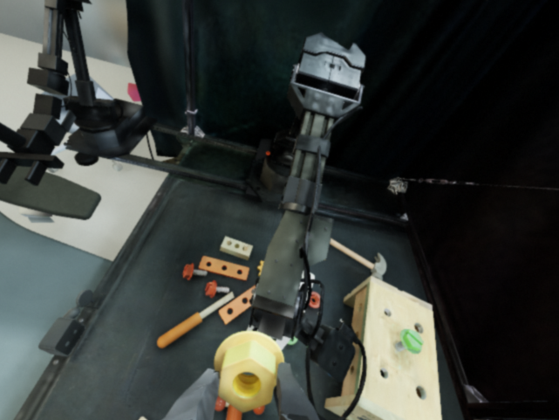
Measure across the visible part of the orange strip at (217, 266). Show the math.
True span ≈ 10.9 cm
Edge pixels: (200, 262), (247, 274)
Span in pixels = √((247 − 200)² + (274 − 262)²) = 49 px
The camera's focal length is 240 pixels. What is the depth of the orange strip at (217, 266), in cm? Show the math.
Distance = focal length × true span ÷ span in pixels = 240 × 10.9 ÷ 49 = 53.4 cm
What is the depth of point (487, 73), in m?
0.604
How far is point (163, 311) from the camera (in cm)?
47.4
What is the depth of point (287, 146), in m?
0.623
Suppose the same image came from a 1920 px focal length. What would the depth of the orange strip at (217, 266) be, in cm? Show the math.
Distance = focal length × true span ÷ span in pixels = 1920 × 10.9 ÷ 49 = 427.1 cm
